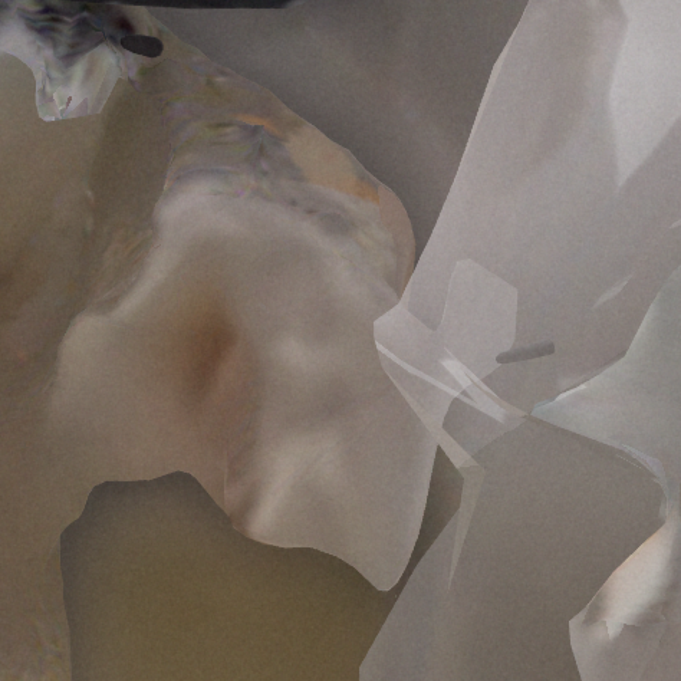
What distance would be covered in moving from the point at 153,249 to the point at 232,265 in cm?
1.2

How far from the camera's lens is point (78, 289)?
397 mm

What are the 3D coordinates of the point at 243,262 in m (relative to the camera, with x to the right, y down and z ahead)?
(-0.014, -0.011, 0.377)

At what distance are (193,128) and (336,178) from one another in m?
0.022

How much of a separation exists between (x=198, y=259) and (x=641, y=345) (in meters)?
0.083

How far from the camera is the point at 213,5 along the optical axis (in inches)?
15.45

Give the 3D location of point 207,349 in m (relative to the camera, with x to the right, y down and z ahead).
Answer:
(-0.019, 0.001, 0.380)

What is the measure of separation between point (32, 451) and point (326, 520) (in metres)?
0.048

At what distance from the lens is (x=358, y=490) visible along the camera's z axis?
35.9cm

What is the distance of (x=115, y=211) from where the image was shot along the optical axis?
0.399 metres

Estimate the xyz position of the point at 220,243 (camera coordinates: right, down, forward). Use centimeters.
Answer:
(-1.7, -1.4, 37.7)

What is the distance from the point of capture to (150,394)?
0.379 m

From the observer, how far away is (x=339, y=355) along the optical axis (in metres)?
0.366

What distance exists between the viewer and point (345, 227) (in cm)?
37.3

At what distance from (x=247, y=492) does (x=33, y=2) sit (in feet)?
0.266

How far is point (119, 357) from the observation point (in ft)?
1.239

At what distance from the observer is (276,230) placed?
0.376 metres

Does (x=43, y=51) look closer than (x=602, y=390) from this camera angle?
No
